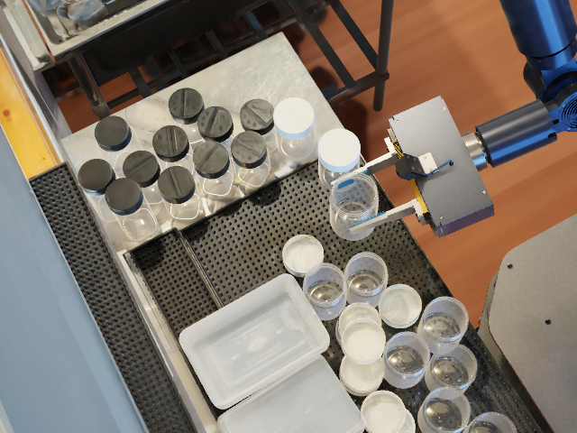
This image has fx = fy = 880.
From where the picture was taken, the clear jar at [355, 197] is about 1.18 m away.
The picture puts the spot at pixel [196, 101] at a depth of 1.34 m.
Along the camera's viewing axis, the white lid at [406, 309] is 1.29 m out.
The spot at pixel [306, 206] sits 1.36 m from the camera.
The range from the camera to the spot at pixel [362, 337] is 1.23 m.
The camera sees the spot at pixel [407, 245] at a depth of 1.32 m.
